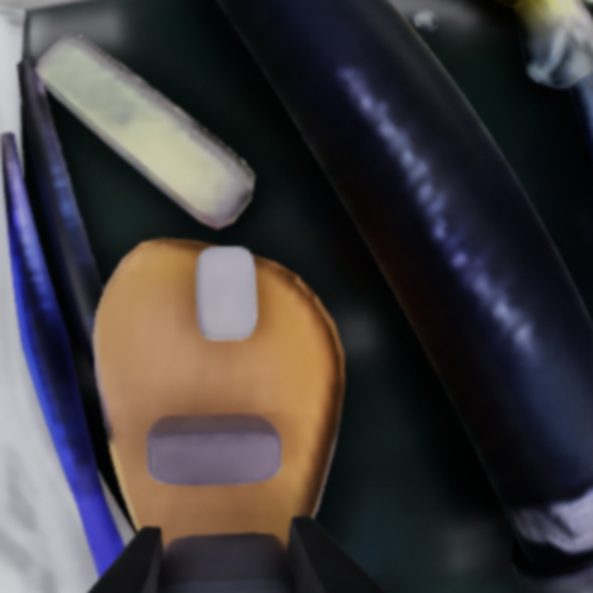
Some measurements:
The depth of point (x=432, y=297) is ninety-eight millimetres.
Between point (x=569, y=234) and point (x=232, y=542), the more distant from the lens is point (x=569, y=234).
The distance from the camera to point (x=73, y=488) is one hundred millimetres.
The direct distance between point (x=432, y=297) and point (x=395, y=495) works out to fifty-six millimetres.
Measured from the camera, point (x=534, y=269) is ninety-one millimetres away.
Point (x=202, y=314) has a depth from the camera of one hundred one millimetres.
